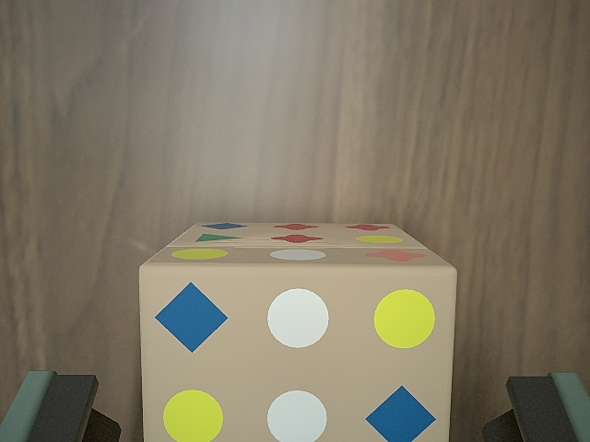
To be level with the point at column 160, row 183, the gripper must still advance five centimetres.
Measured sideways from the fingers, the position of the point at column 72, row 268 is six centimetres to the left.
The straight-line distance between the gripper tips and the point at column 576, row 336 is nine centimetres.
